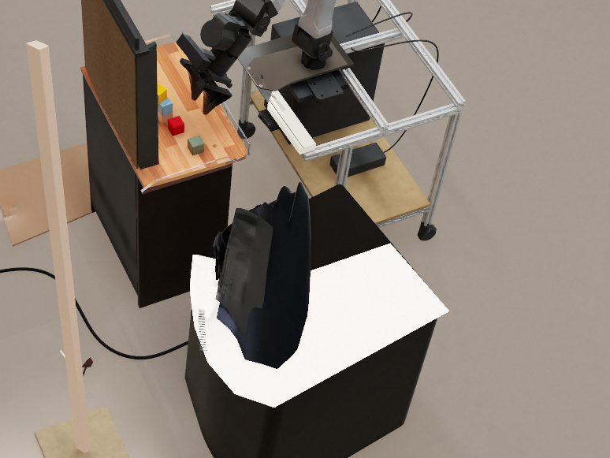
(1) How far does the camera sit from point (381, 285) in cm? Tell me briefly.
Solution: Depth: 276 centimetres.
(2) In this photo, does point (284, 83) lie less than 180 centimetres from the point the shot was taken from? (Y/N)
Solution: N
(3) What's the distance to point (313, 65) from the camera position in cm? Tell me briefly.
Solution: Depth: 303 centimetres.
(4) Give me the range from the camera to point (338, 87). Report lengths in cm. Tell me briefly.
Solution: Close to 305 centimetres.
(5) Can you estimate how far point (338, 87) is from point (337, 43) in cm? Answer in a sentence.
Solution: My estimate is 13 centimetres.
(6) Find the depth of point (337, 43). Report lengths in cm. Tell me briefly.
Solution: About 311 centimetres.
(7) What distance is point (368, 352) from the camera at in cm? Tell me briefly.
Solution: Maybe 265 centimetres.
